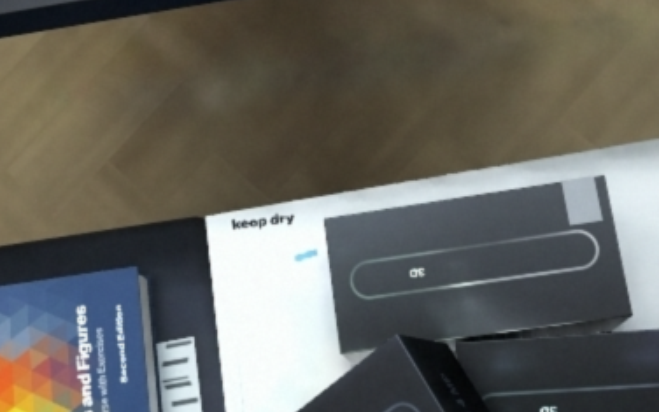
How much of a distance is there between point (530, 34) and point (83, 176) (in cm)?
70.8

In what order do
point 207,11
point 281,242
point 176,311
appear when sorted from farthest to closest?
point 207,11
point 176,311
point 281,242

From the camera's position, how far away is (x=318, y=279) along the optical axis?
71.5 cm

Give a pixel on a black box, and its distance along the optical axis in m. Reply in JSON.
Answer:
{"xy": [542, 390], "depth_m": 0.595}

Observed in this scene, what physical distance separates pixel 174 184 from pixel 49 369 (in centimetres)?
61.8

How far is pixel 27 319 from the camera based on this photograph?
76.5 centimetres

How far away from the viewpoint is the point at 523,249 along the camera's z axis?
62.3cm

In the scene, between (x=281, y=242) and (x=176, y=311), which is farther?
(x=176, y=311)

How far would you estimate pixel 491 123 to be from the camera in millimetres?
1302

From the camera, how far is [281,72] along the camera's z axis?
137.0 cm

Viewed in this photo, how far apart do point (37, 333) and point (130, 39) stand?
30.07 inches

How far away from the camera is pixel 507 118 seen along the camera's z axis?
1.30 metres

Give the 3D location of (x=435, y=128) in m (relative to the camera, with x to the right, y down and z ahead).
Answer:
(0.155, -0.112, 1.312)

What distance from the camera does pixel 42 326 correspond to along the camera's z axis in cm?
76.2

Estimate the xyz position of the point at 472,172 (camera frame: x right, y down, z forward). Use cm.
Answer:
(11.5, -2.6, 72.1)

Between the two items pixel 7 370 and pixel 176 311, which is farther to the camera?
pixel 176 311

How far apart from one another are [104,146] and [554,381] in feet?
3.13

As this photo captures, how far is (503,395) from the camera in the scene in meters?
0.60
